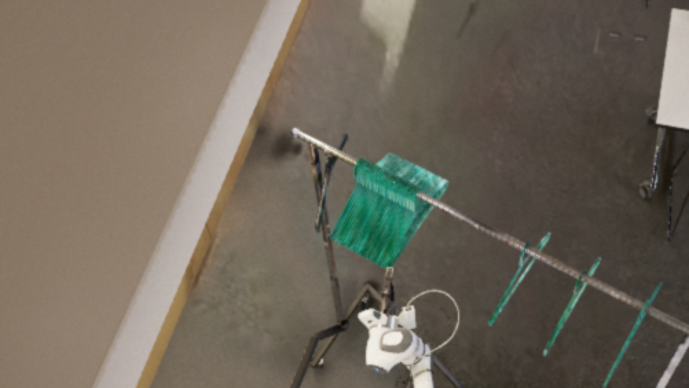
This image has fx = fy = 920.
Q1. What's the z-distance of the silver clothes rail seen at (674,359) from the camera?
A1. About 2.85 m

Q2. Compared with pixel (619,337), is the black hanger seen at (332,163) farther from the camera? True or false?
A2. False

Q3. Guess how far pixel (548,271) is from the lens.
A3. About 4.62 m

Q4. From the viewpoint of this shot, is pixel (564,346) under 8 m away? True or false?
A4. True

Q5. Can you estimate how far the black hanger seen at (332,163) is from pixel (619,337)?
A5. About 1.96 m

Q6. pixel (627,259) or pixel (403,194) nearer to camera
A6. Pixel (403,194)

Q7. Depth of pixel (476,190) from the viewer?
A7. About 4.92 m

